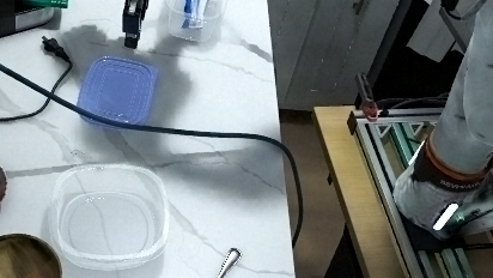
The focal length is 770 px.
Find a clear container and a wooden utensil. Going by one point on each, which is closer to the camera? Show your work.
Clear container: pixel (91, 229), depth ≈ 111.7 cm
Wooden utensil: pixel (30, 272), depth ≈ 67.8 cm
Depths: 67.8 < 111.7
Closer to the camera: wooden utensil
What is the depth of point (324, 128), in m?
1.63
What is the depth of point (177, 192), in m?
1.20
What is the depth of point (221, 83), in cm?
138.1
